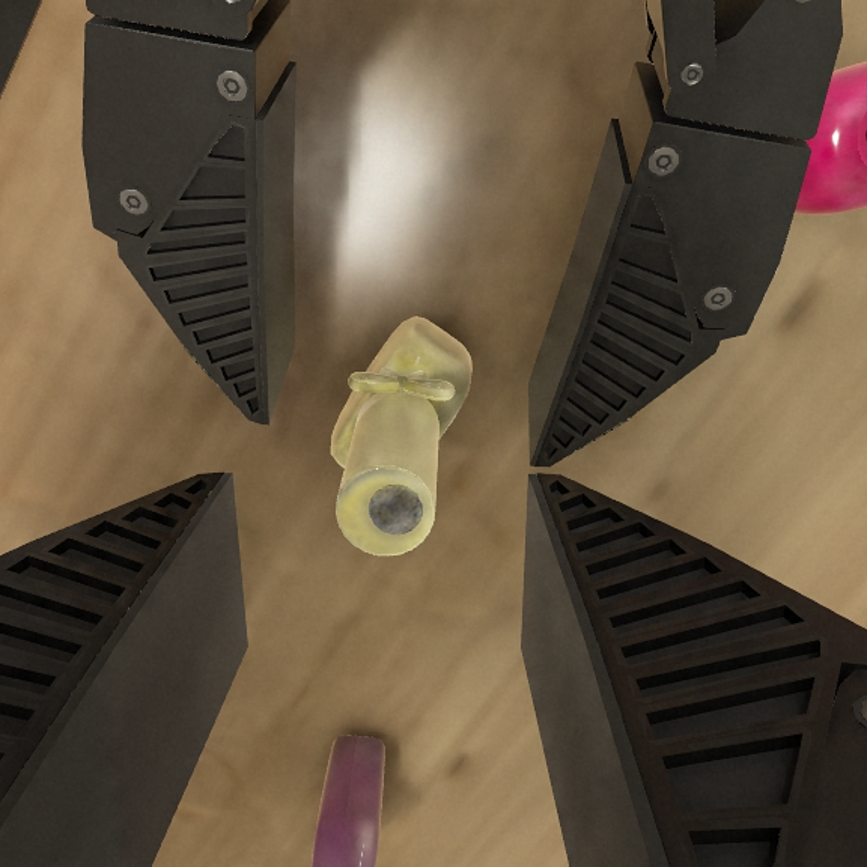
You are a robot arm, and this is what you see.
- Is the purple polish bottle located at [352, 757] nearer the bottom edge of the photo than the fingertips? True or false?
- True
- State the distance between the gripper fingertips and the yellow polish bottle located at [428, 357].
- 0.064 meters
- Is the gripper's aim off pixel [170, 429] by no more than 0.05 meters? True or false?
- False
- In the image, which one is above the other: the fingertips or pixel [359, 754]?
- The fingertips
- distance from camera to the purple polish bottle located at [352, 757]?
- 0.223 meters
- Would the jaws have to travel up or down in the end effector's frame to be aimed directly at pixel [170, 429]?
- Down
